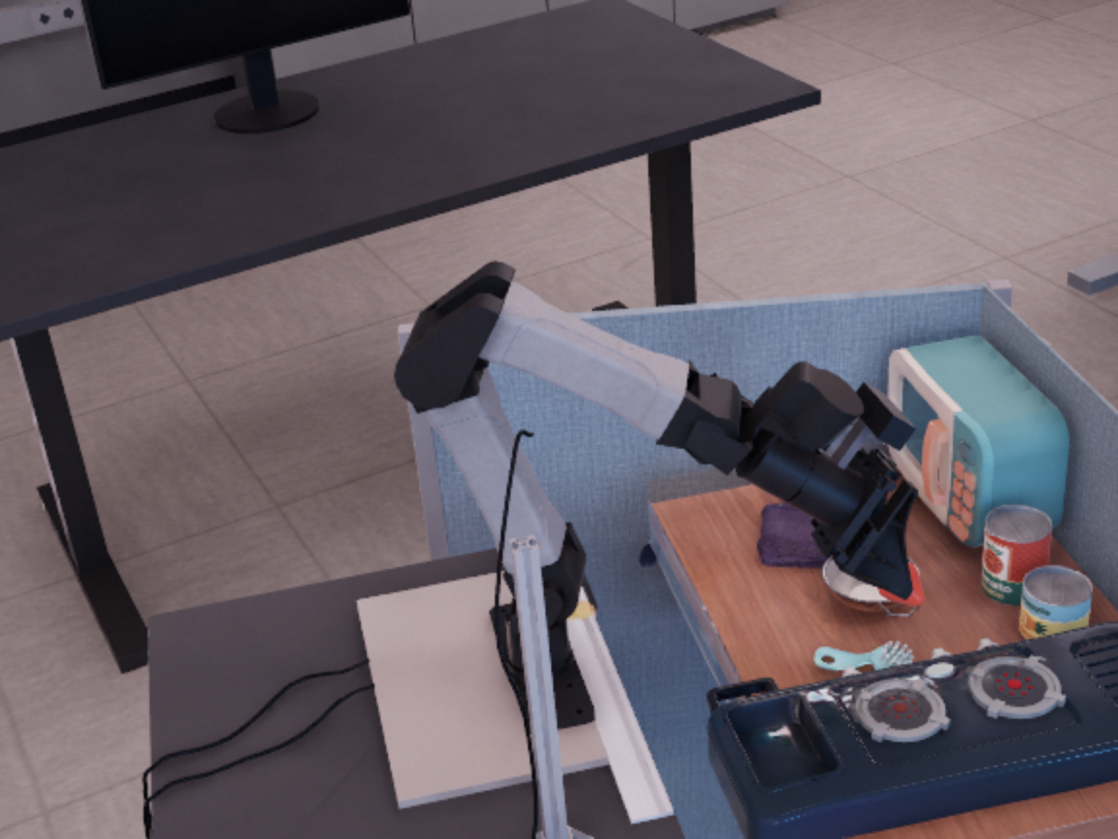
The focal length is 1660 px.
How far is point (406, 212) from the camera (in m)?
2.688
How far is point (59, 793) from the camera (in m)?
2.654
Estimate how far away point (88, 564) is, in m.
3.107
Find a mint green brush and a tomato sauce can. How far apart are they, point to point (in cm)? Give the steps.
Mint green brush: pixel (880, 659), depth ≈ 162.1 cm
Tomato sauce can: pixel (1002, 577), depth ≈ 168.9 cm
Offset across the image ≈ 15.9 cm
Depth offset = 168.9 − 162.1 = 6.8 cm
Total distance = √(offset across the image² + depth offset²) = √(15.9² + 6.8²) = 17.3 cm
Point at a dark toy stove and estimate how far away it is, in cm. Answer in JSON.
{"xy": [924, 731], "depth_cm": 148.9}
